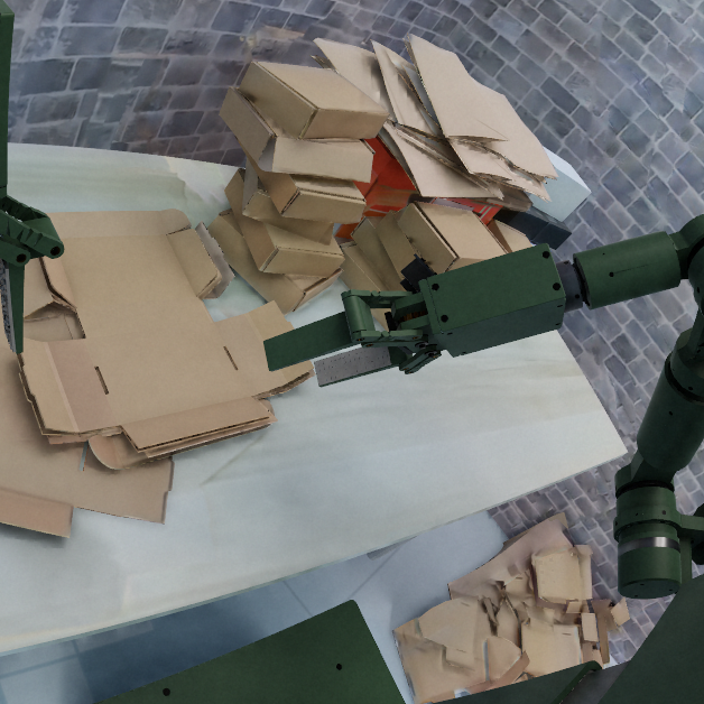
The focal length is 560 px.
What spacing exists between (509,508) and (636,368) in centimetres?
64.0

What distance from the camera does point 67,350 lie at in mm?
461

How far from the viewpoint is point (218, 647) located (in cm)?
106.4

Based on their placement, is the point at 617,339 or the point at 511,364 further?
the point at 617,339

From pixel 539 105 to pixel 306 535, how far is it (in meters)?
1.31

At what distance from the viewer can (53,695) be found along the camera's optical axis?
81.1 centimetres

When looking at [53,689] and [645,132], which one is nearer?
[53,689]

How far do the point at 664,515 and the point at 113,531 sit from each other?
51.4 cm

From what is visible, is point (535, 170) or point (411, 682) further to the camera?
point (411, 682)

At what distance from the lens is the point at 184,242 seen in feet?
2.04

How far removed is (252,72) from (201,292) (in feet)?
0.81

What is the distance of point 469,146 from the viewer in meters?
0.74

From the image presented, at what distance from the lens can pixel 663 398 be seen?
425 millimetres

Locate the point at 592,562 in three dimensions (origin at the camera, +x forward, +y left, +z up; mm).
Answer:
(1634, -798, -659)

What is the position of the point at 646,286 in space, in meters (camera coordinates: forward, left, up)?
(0.366, -0.210, 0.052)

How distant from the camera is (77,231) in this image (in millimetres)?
552

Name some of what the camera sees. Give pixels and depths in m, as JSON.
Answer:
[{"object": "stacked box", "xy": [279, 150], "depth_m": 0.541}, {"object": "cardboard sheet", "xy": [140, 327], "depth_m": 0.528}, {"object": "light brown packaging", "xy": [453, 100], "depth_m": 0.732}]

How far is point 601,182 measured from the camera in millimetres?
1342
